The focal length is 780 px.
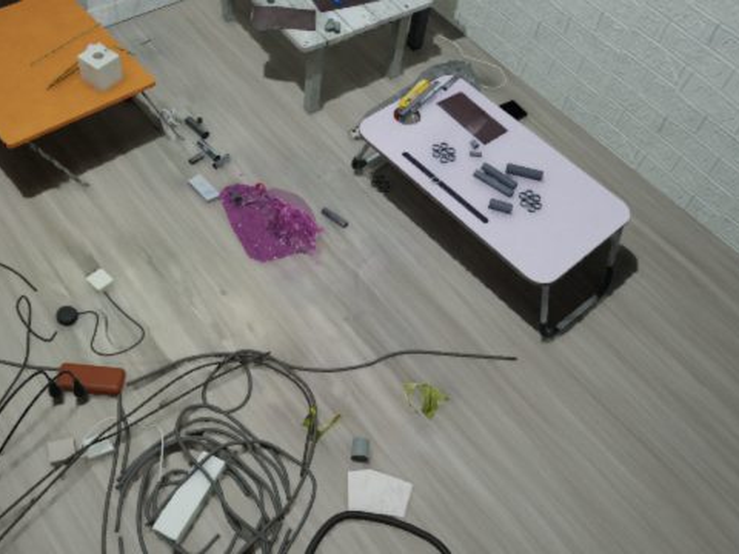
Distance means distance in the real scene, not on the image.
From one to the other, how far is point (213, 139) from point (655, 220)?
4.744 ft

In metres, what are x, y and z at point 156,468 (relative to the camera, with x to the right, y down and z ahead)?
(-0.507, 0.456, 1.856)

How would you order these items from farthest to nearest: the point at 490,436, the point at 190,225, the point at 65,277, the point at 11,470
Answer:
the point at 190,225 > the point at 65,277 > the point at 490,436 > the point at 11,470

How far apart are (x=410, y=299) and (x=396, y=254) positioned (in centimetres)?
16.2

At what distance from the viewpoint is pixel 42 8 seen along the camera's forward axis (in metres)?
2.372

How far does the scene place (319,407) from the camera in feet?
6.561

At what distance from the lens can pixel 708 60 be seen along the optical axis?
224.9 centimetres

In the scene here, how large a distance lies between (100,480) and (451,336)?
3.205ft

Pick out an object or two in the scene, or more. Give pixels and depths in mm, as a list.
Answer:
- white paper [370,485]: 1880 mm
- brown sandpaper [470,113]: 2310 mm
- small orange table [17,114]: 2104 mm
- purple plastic bag [274,233]: 2251 mm
- low plank table [365,17]: 2464 mm
- folding side table [570,202]: 2147 mm

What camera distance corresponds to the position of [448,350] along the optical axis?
84.46 inches

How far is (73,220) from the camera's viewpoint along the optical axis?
225.4 cm

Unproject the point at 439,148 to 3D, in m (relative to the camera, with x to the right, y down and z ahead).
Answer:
(0.197, -0.362, 2.200)

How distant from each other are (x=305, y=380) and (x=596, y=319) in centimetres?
86.7

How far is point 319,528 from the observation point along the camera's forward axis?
1818 mm

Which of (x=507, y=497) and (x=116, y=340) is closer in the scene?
(x=507, y=497)

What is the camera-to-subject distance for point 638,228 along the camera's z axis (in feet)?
8.183

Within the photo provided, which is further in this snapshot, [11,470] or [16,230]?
[16,230]

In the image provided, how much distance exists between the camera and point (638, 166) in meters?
2.633
